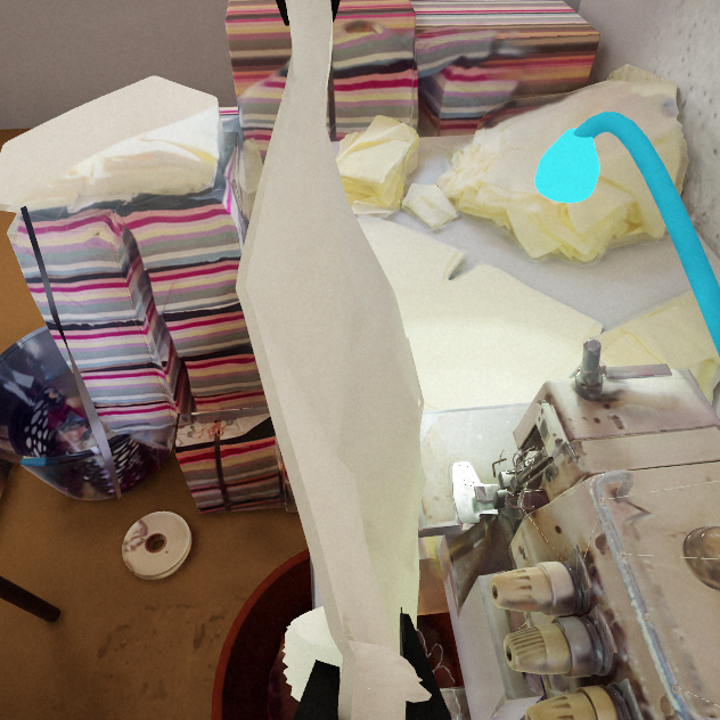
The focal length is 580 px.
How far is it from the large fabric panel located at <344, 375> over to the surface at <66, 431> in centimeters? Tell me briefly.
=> Around 118.2 centimeters, point to point.
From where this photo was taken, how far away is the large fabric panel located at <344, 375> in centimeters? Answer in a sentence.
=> That's 19.0 centimeters.
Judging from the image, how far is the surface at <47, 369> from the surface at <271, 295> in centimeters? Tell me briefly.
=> Estimated: 139.8 centimeters.
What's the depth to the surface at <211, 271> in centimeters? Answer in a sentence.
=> It's about 90.3 centimeters away.
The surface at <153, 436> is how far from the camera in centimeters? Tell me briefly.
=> Maybe 122.9 centimeters.
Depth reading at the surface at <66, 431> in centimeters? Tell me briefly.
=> Estimated at 119.6 centimeters.
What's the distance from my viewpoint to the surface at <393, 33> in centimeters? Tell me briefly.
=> 93.1 centimeters or so.
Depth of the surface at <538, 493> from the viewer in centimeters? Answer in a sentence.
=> I'd say 34.3 centimeters.
